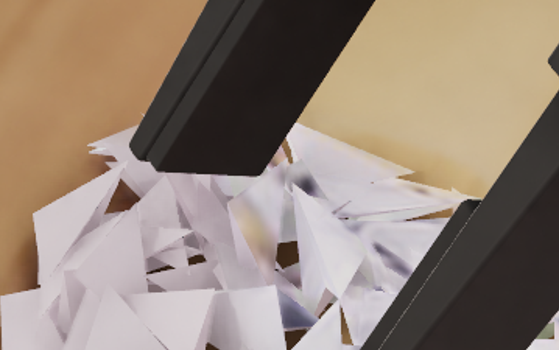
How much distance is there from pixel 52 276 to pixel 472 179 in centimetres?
8.7

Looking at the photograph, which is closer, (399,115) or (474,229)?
(474,229)

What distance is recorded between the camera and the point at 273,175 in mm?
744

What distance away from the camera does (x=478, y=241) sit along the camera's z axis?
0.54m

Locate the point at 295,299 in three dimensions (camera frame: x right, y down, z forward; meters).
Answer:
(0.003, 0.024, 0.740)

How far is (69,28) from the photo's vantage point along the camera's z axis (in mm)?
787

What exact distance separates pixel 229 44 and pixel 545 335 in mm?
173

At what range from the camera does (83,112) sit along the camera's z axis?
0.77m

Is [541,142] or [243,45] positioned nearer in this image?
[541,142]

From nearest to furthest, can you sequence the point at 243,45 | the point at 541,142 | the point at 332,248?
the point at 541,142
the point at 243,45
the point at 332,248

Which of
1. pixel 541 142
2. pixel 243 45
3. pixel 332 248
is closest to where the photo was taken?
pixel 541 142

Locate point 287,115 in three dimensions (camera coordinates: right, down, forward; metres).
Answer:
(0.001, -0.009, 0.597)

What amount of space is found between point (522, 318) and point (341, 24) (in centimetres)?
6.0

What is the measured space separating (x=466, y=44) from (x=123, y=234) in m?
0.09

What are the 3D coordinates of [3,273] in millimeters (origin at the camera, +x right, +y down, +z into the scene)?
(-53, 19, 750)

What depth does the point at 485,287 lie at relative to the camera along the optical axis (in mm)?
544

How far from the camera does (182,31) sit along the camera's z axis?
2.581ft

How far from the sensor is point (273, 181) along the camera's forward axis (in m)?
0.74

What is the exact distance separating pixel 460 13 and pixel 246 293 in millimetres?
94

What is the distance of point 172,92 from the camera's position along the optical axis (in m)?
0.59

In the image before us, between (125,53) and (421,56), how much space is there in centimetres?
6.0

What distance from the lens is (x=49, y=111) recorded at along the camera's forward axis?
2.540ft
